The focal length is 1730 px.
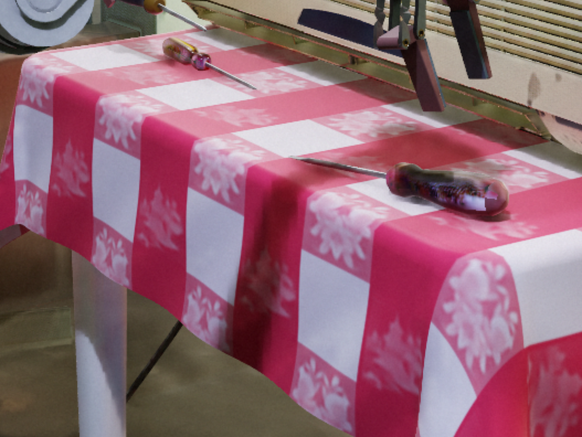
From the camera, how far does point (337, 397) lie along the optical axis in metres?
1.476

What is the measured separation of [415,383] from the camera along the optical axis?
1.387 m

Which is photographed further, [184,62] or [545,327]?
[184,62]

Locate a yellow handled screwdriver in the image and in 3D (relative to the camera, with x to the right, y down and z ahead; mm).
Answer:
(186, 55), at (-116, -180, 1909)

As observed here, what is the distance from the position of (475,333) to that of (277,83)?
580mm

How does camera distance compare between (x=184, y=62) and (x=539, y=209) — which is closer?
(x=539, y=209)

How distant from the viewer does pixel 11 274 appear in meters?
3.181

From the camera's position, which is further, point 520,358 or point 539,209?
point 539,209

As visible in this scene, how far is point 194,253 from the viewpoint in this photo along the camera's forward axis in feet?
5.460

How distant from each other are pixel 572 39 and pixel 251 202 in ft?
1.058

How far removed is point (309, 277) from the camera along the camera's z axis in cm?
149.7

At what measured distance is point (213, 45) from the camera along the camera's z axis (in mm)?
2006

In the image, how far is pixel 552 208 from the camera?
1.444 m

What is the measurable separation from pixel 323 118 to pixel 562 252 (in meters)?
0.415

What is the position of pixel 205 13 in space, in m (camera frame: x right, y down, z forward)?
(-0.102, -0.245, 2.065)

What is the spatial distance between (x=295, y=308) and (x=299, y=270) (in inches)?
1.48

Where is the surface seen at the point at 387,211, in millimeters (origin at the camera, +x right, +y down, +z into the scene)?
(80, -6, 1438)

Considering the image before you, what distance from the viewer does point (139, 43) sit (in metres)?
2.019

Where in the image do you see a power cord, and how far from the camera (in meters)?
(172, 331), 2.270 meters
